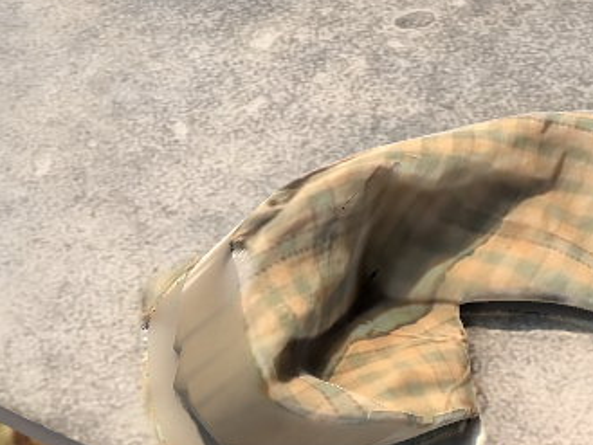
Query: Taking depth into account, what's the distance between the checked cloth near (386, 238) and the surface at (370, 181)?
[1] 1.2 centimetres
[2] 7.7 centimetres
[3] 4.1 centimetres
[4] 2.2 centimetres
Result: [3]
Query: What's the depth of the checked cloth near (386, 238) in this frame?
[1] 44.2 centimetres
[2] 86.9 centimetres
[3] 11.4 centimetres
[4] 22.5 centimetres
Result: [1]
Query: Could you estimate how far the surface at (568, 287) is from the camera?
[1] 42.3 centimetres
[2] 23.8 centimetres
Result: [1]
